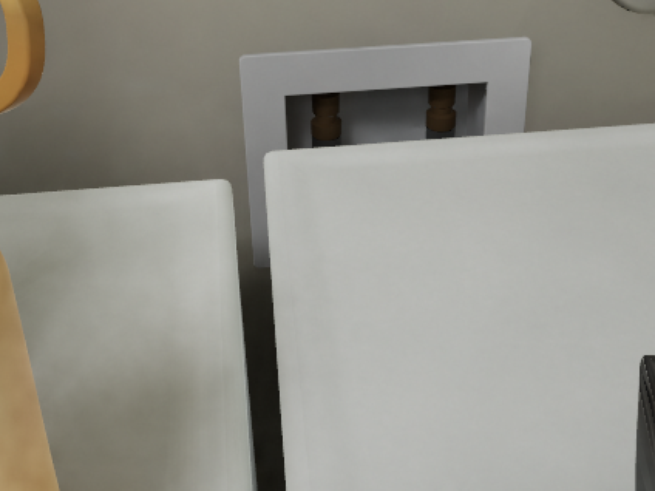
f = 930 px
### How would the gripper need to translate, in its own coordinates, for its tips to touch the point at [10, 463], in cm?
It needs 8.6 centimeters to the left, 6.5 centimeters down and 13.6 centimeters forward.

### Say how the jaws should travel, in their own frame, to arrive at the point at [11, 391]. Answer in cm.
The hand-frame displacement from the fingertips to the point at [11, 391] is 8.4 centimeters to the left, 4.3 centimeters down and 13.5 centimeters forward.

